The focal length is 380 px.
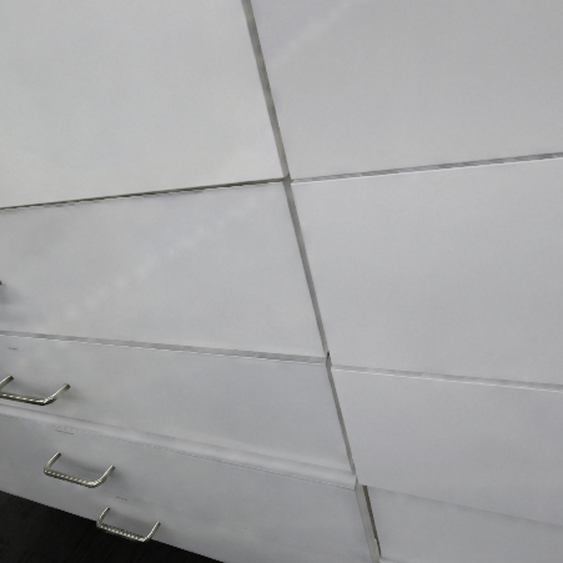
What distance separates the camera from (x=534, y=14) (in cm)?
13.5

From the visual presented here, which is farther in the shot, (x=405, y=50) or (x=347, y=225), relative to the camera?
(x=347, y=225)

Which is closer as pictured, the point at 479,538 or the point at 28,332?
the point at 479,538

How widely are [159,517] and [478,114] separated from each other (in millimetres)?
659

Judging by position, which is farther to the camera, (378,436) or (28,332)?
(28,332)

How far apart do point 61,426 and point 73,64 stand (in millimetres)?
458

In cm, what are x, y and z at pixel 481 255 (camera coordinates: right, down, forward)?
(10.7, -1.4, 19.6)

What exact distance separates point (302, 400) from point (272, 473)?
11.5 cm

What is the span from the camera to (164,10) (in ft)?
0.617

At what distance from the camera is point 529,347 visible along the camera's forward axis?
0.706ft

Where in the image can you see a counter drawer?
[452,260]

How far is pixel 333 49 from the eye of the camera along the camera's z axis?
0.556 feet

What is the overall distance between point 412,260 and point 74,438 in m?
0.510

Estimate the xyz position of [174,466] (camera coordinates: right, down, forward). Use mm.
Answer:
(-119, 207, 471)

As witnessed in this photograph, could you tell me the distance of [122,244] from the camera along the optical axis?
0.303m

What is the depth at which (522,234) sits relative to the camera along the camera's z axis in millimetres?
182

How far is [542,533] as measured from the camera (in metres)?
0.317

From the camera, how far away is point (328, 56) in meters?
0.172
